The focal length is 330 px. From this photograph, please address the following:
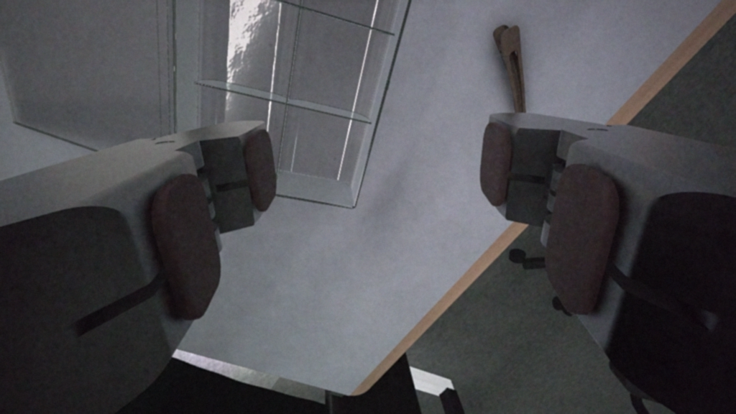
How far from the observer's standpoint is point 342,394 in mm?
474

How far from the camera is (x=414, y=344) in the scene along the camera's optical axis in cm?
138.4

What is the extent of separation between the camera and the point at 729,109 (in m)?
1.024

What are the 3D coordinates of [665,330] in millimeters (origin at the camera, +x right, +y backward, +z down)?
(46, -51, 19)

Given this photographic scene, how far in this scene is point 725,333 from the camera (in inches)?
1.76

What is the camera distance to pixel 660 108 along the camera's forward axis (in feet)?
3.250

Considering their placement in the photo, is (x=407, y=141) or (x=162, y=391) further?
(x=162, y=391)

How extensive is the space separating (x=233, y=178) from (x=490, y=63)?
0.713ft

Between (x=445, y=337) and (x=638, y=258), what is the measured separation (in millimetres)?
1471

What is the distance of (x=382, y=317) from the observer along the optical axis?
1.199 ft

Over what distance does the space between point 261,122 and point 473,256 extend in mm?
266

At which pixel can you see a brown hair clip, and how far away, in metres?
[507, 37], 0.224 metres

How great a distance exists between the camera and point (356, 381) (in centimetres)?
41.7

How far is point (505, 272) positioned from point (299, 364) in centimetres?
105.4

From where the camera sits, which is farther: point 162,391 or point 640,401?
point 162,391

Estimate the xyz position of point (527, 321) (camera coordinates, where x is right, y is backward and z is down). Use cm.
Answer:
(68.6, -140.6, 49.4)

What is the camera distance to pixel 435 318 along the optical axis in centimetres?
42.1

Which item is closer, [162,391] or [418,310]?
[418,310]
